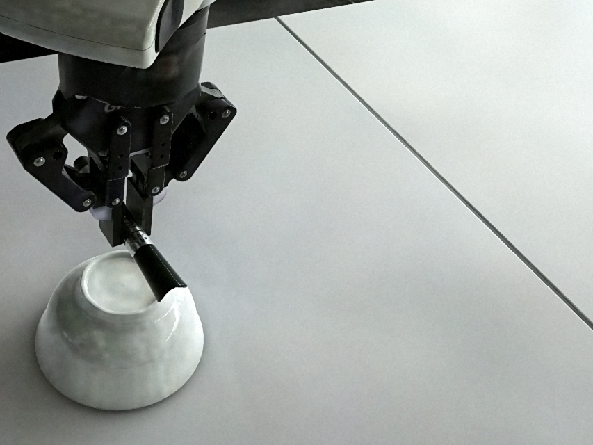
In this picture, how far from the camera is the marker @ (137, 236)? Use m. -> 0.457
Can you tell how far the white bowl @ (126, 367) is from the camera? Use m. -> 0.499
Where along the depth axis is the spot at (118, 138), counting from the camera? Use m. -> 0.395
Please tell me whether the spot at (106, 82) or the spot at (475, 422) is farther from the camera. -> spot at (475, 422)
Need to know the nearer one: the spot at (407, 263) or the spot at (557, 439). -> spot at (557, 439)
